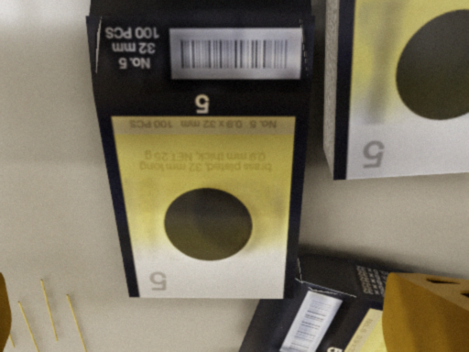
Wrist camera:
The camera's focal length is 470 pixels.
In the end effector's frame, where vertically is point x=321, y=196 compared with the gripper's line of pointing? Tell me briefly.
0.006 m up relative to the gripper axis.

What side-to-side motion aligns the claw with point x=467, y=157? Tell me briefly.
Probably 0.065 m to the right.

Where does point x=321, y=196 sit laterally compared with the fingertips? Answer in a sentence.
That's 0.035 m to the right.

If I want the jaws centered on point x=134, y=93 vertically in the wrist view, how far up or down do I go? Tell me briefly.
Estimate: 0.041 m up.

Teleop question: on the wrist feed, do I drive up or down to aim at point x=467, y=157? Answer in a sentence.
Go up.

